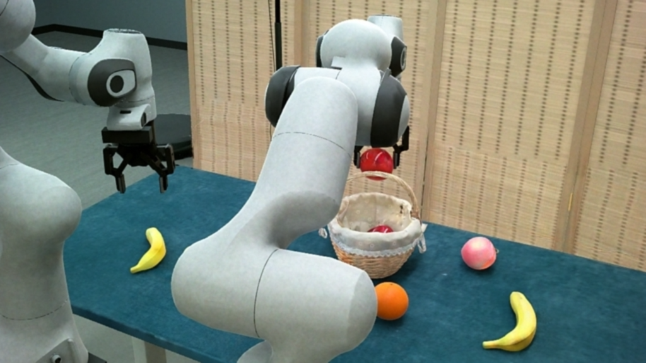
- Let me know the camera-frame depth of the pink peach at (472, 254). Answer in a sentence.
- The pink peach at (472, 254) lies at roughly 1.46 m from the camera.
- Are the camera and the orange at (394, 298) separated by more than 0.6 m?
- yes
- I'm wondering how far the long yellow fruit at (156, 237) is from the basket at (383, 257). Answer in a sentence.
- The long yellow fruit at (156, 237) lies at a distance from the basket at (383, 257) of about 0.54 m.
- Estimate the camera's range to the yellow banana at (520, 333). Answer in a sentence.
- From the lens, the yellow banana at (520, 333) is about 1.23 m away.
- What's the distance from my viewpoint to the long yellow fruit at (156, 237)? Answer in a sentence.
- The depth of the long yellow fruit at (156, 237) is 1.54 m.
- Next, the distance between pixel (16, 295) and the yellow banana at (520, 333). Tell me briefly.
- Pixel (16, 295) and the yellow banana at (520, 333) are 0.89 m apart.
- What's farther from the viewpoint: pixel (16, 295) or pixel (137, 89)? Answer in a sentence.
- From the camera's viewpoint, the farther of pixel (16, 295) and pixel (137, 89) is pixel (137, 89).
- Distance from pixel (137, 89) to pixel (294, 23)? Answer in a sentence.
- A string stretched from pixel (294, 23) to pixel (137, 89) would measure 1.14 m.
